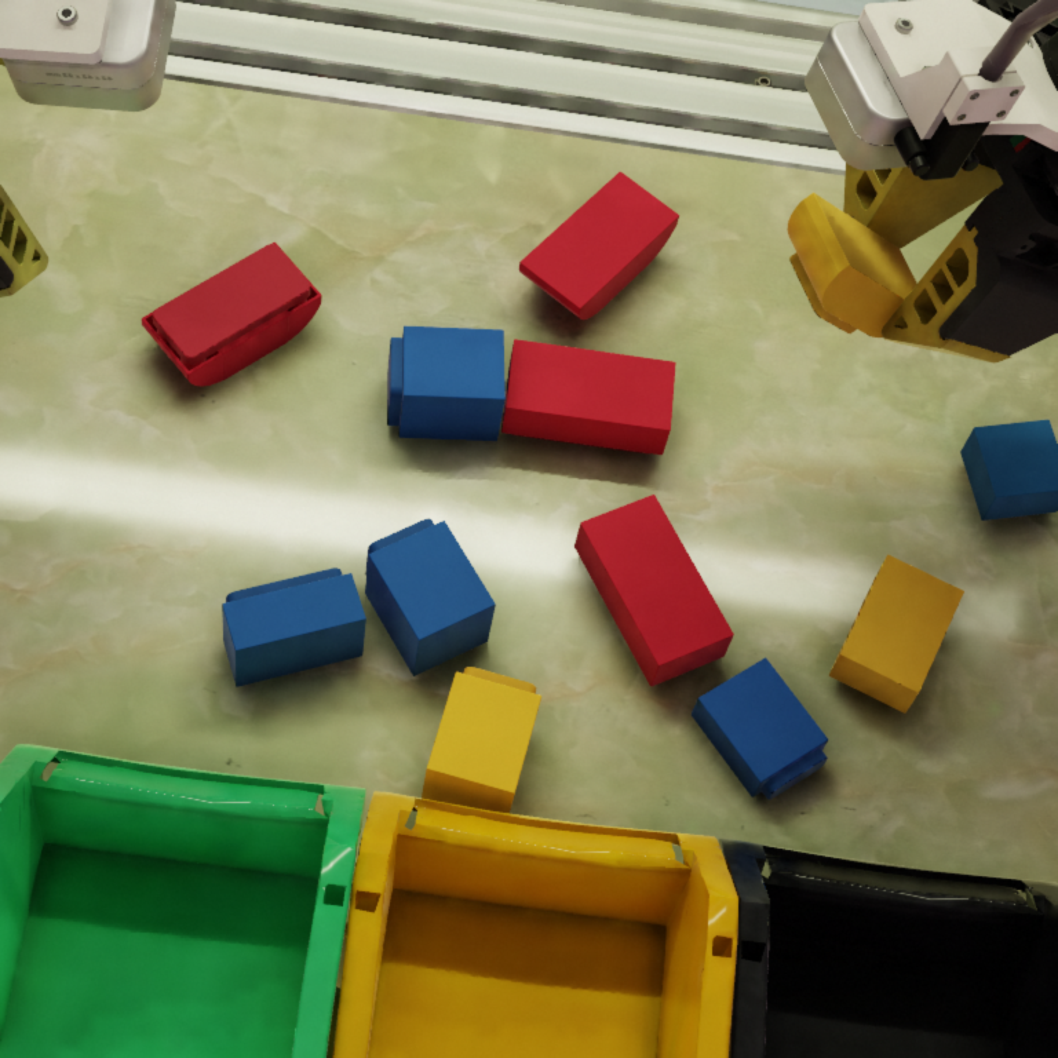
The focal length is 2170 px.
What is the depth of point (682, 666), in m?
0.796
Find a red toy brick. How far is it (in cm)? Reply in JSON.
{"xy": [631, 566], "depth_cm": 80.1}
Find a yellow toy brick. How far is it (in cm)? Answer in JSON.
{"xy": [843, 280], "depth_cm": 71.7}
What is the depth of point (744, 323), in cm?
88.8
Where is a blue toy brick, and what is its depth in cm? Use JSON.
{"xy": [437, 572], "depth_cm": 78.3}
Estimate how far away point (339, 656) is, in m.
0.792
